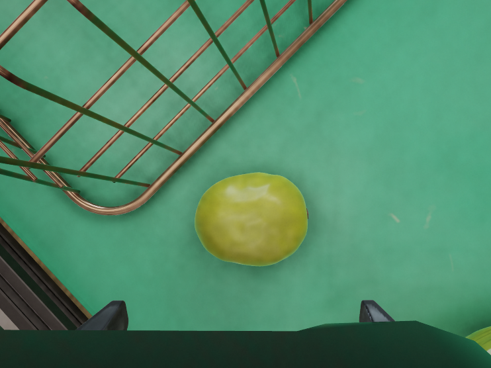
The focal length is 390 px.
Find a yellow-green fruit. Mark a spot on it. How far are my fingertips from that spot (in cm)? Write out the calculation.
Where the fingertips would meet: at (243, 314), depth ≈ 13.0 cm
Yellow-green fruit: at (277, 229), depth ≈ 17.4 cm
Forward = object depth - fingertip depth = 17.4 - 13.0 = 4.4 cm
Right of the fingertips ≈ 1.2 cm
Down from the fingertips ≈ -2.2 cm
Straight-line distance = √(forward² + right² + down²) = √(4.4² + 1.2² + (-2.2)²) = 5.1 cm
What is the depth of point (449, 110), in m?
0.212
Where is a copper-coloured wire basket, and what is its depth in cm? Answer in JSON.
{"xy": [29, 10], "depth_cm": 9.6}
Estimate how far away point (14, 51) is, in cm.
22.1
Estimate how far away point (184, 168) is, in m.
0.218
